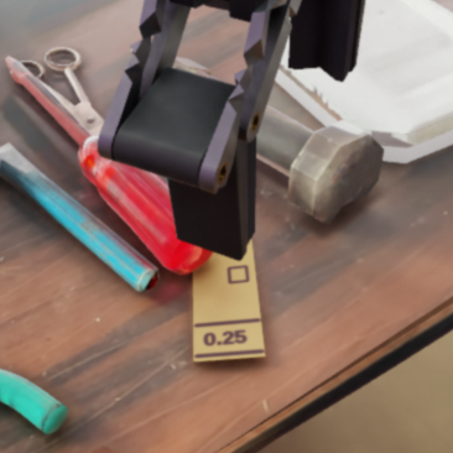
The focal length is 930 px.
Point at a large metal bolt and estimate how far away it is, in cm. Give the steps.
Location: (317, 156)
Edge pixels: (306, 211), (323, 127)
Size in the image = sqrt((323 - 306)^2 + (211 - 127)^2) = 86 px
Real size: about 4.1 cm
Depth = focal length * real size / size in the image = 930 * 4.1 / 86 = 44.3 cm
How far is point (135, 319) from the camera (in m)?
0.441
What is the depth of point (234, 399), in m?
0.403
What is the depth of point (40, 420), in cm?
39.1
